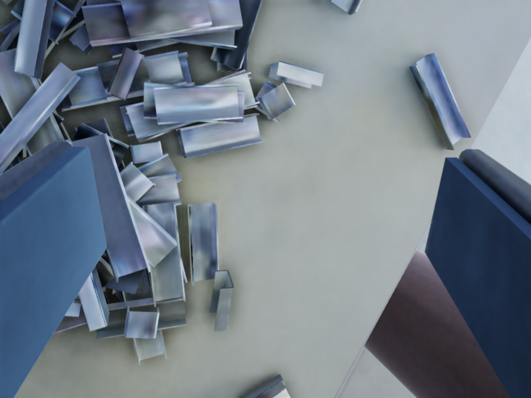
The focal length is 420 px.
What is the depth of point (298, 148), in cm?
20.6
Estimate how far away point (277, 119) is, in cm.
19.4
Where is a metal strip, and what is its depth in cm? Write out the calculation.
Pixel: (443, 114)
Edge pixels: (421, 58), (458, 140)
Size in the image = √((458 - 421)² + (140 - 58)²) = 90 px
Actual size ≈ 5.0 cm
Distance from the camera = focal length · actual size / size in the image = 420 · 5.0 / 90 = 23.3 cm
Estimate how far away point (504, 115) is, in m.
1.168
